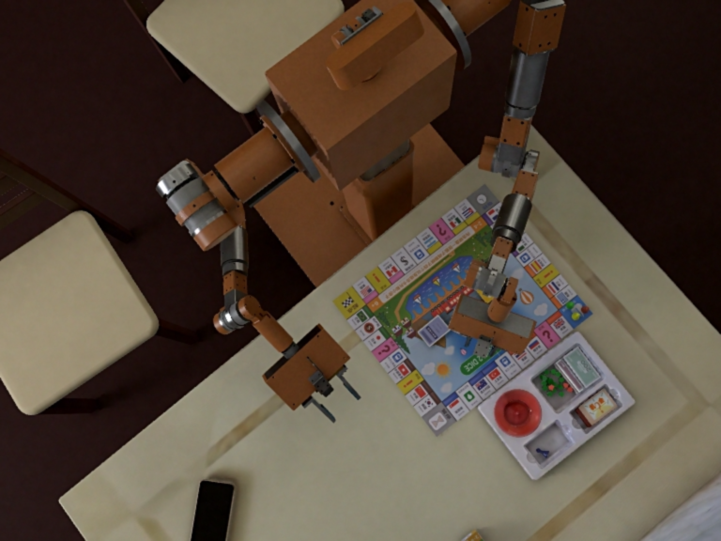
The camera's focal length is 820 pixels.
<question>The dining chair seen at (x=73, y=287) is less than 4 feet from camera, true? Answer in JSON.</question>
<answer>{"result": false}</answer>
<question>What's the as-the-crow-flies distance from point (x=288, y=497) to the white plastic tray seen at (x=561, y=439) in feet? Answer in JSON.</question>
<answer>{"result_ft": 2.0}</answer>
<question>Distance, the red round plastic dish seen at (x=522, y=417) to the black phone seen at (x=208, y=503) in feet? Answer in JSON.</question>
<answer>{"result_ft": 2.3}</answer>
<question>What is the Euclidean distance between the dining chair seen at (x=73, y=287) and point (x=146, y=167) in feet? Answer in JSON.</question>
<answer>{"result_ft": 2.2}</answer>
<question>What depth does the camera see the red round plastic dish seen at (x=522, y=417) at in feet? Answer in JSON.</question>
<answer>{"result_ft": 5.8}</answer>
